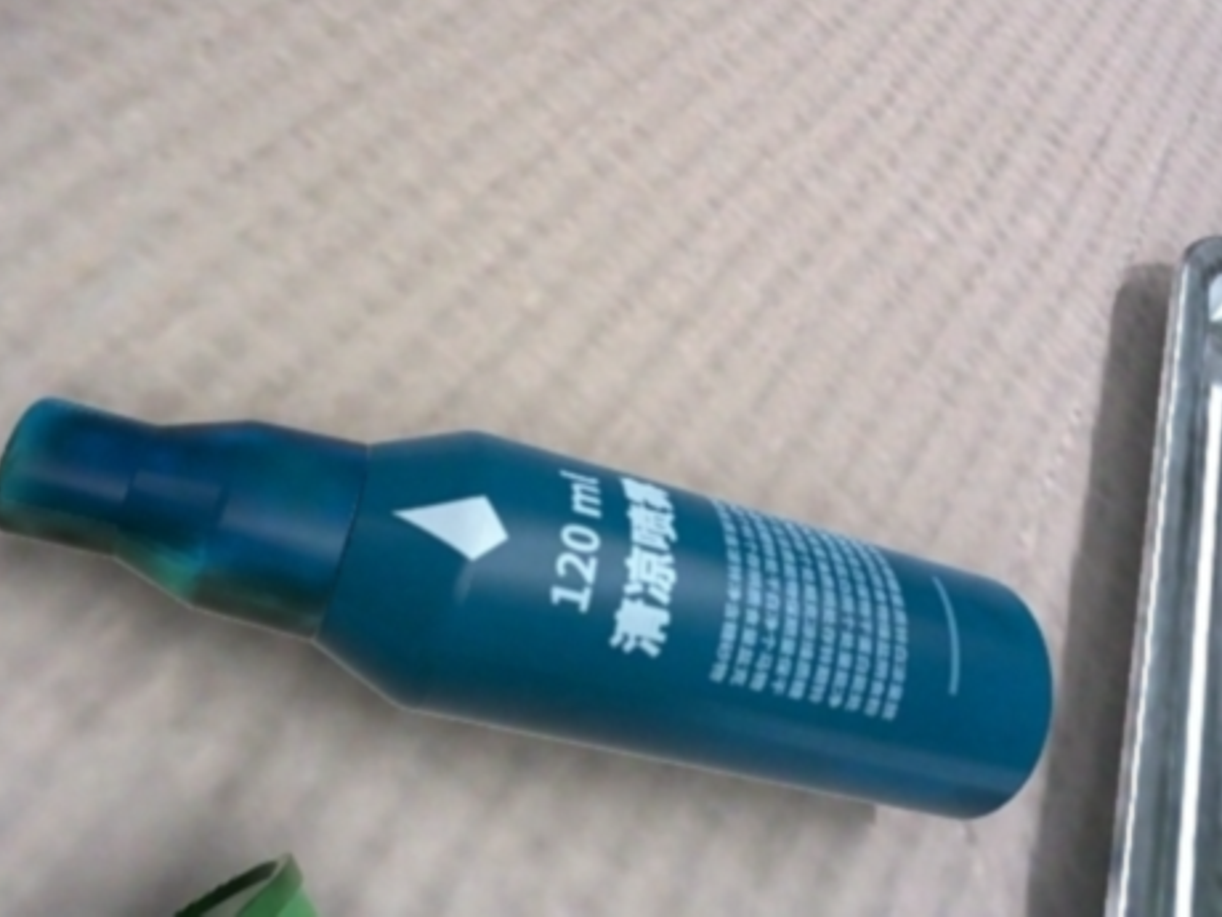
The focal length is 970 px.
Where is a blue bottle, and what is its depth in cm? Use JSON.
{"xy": [769, 647], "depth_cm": 13.8}
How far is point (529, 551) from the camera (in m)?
0.130
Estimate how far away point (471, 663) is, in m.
0.128
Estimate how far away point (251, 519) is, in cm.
12.5
